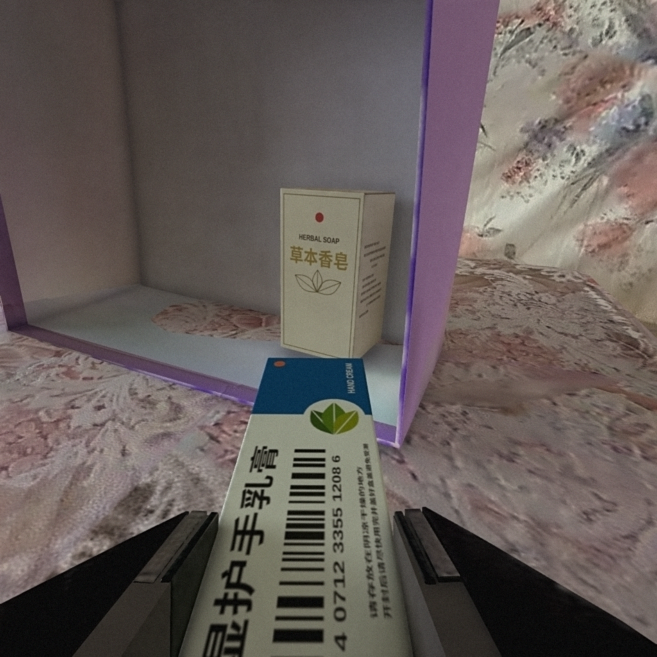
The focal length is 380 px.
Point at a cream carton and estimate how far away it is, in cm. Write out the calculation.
Pixel: (325, 311)
Edges: (281, 272), (387, 274)
Size in pixels = √((387 − 281)² + (274 − 272)²) = 106 px
True size ≈ 6.8 cm
Depth = focal length × true size ÷ size in pixels = 380 × 6.8 ÷ 106 = 24.4 cm
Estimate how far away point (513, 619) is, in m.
0.042
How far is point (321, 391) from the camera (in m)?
0.109
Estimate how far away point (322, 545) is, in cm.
6.6
